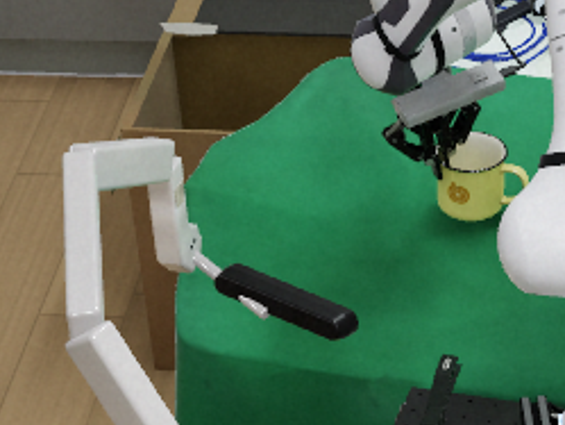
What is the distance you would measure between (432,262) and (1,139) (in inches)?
73.03

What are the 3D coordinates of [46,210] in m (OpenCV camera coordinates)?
(-0.451, -0.004, 4.330)

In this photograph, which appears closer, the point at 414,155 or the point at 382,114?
the point at 414,155

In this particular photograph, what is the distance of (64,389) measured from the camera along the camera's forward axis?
387.6cm

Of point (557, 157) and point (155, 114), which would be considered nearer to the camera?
point (557, 157)

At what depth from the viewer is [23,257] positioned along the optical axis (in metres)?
4.206

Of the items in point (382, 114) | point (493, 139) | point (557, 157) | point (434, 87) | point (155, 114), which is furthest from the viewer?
point (155, 114)

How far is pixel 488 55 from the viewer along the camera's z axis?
10.817ft

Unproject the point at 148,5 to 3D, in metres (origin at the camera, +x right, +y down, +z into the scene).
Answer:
(-0.268, -0.413, 4.522)

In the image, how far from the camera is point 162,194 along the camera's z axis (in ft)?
7.898

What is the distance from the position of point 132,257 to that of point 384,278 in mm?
1391

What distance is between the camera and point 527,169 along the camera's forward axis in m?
3.026

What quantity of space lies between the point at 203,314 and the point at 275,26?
44.70 inches

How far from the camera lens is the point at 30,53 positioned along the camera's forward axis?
472.2 cm

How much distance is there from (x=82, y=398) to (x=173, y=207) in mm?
1490

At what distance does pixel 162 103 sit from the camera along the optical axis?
151.67 inches

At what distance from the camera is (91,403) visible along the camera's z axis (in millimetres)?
3840
